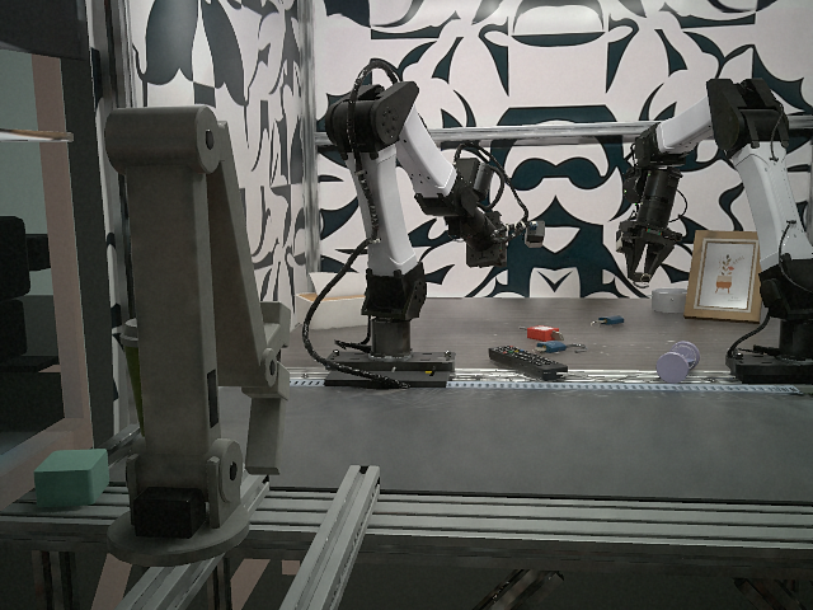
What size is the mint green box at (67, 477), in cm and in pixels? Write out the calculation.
Real size ≈ 7.5 cm
Opposite edges: (34, 479), (109, 476)
Apparent size = √((109 − 34)² + (479 − 476)²) = 75 px
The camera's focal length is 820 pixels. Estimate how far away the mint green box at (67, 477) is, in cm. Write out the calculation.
Distance = focal length × real size / apparent size = 820 × 7.5 / 75 = 82.0 cm
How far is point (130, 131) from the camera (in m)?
0.45
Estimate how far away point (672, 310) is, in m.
1.75
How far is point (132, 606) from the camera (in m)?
0.57
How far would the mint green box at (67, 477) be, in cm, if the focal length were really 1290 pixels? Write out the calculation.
Distance = focal length × real size / apparent size = 1290 × 7.5 / 75 = 129.0 cm
